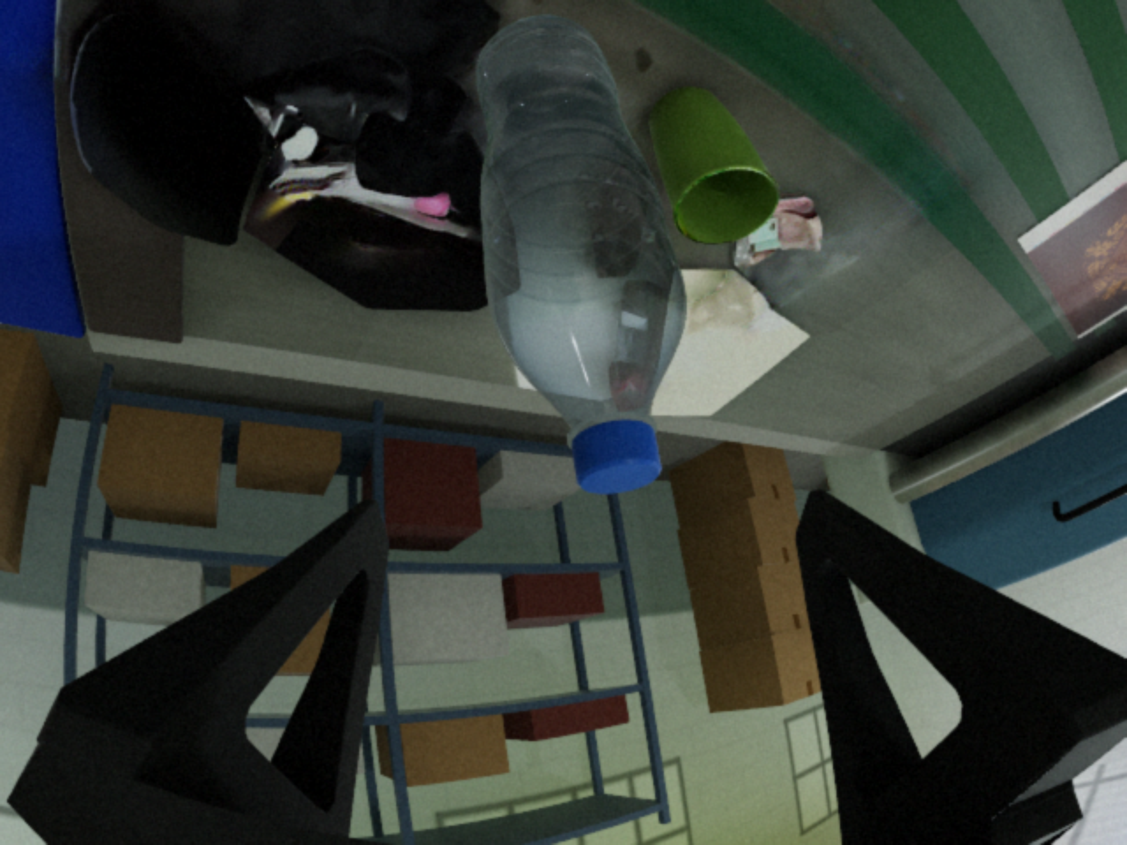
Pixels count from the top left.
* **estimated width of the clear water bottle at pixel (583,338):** 7.6 centimetres
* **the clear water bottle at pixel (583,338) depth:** 20.0 centimetres
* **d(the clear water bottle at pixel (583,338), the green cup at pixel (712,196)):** 24.9 centimetres
